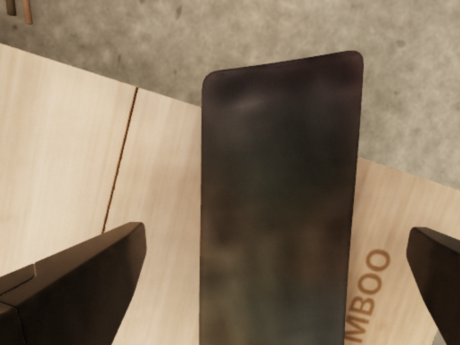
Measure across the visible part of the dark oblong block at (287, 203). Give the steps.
Physical size ≈ 4.8 cm
Opposite edges: (200, 202), (353, 204)
Size in pixels = √((353 - 200)² + (204 - 202)²) = 153 px
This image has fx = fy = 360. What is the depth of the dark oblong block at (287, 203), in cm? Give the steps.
Depth = focal length × physical size / size in pixels = 360 × 4.8 / 153 = 11.3 cm
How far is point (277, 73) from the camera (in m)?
0.11
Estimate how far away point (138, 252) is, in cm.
10.2
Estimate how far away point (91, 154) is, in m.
0.14
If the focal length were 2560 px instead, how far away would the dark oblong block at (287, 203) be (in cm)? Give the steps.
Depth = focal length × physical size / size in pixels = 2560 × 4.8 / 153 = 80.3 cm
